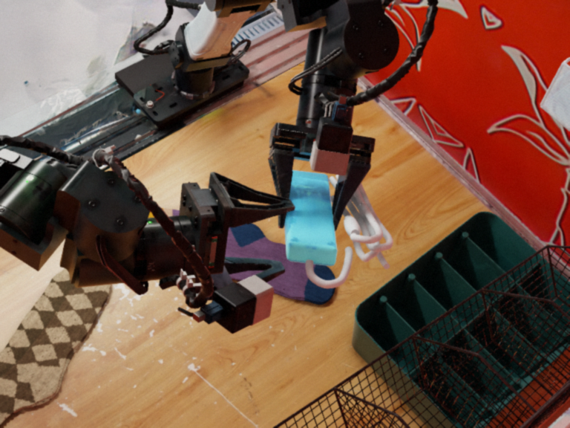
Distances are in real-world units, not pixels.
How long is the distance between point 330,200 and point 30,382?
0.514m

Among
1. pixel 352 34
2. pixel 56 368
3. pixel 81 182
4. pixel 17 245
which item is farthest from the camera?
pixel 56 368

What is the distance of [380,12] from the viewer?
2.749 ft

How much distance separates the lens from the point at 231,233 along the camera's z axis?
1362 millimetres

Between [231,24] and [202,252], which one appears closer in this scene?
[202,252]

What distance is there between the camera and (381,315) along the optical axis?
1.281 m

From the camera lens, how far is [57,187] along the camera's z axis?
0.788m

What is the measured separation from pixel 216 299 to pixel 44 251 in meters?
0.154

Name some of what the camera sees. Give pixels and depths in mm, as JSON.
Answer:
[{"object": "black wire basket", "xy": [555, 403], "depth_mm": 928}, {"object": "light blue block", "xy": [315, 198], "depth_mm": 943}]

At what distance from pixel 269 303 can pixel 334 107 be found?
19.1cm

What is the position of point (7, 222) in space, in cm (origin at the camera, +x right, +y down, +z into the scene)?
(-23.7, 0.7, 76.2)

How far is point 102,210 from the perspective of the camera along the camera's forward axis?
709 mm

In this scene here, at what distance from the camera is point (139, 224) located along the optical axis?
713 millimetres

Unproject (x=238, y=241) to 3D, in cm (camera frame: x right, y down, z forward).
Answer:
(-7.0, 4.2, 135.5)

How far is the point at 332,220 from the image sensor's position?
0.911 meters

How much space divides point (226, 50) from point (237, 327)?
689 millimetres

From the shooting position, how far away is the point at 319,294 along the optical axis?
4.349ft

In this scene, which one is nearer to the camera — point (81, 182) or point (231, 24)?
point (81, 182)
